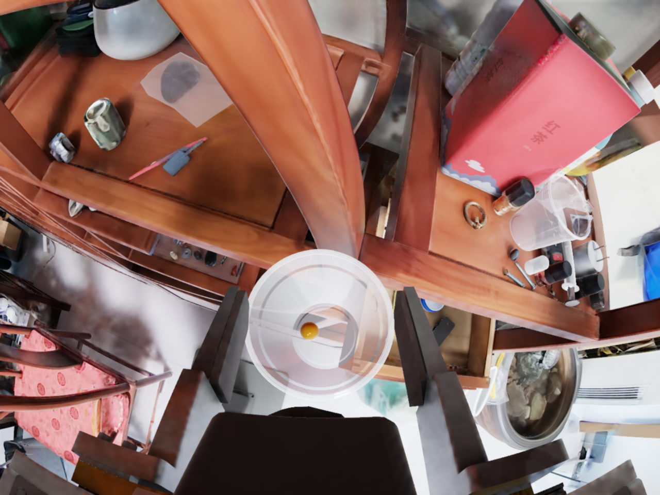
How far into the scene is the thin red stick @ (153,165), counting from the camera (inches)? Approximately 10.3 in
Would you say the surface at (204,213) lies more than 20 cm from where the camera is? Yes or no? Yes
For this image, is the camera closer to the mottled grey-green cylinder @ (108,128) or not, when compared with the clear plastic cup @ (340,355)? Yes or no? No
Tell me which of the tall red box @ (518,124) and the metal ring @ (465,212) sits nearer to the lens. The tall red box
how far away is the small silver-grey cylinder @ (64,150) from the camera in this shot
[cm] Approximately 22.6 cm
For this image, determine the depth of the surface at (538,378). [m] Approximately 1.119 m
